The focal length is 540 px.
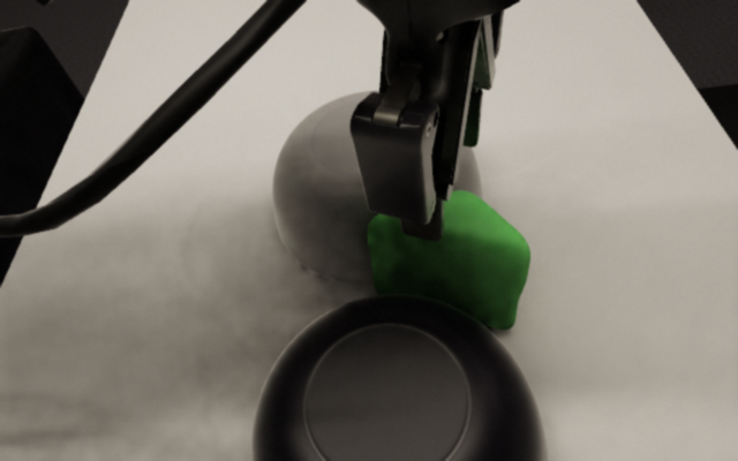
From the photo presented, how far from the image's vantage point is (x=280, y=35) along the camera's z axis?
61.2 centimetres

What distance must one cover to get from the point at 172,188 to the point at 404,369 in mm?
300

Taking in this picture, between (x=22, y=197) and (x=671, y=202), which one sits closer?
(x=671, y=202)

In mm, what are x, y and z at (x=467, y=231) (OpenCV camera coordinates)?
(56, 0, 308)

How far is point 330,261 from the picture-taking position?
38.1 centimetres

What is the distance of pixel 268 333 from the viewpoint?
375mm

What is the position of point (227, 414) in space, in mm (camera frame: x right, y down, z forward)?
(-90, 117, 343)

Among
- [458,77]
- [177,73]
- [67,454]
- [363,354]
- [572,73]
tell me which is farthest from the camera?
[177,73]

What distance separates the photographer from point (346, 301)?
1.257 feet

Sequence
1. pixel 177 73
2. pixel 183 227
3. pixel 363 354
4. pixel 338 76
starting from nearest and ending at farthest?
pixel 363 354
pixel 183 227
pixel 338 76
pixel 177 73

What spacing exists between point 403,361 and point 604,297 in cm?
16.3

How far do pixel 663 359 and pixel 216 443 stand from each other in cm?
27.9

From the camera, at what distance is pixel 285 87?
21.65 inches

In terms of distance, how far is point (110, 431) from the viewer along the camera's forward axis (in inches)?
13.60

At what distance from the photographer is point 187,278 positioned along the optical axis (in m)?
0.414

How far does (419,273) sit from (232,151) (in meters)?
0.246

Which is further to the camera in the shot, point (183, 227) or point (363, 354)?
point (183, 227)

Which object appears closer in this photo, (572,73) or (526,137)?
(526,137)

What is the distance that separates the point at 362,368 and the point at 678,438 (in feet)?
0.601

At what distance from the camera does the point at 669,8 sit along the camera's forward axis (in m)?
1.799

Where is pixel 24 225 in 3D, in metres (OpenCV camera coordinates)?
(-0.104, -0.002, 0.163)

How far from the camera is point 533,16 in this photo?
0.571 metres

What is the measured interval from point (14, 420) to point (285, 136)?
302 mm
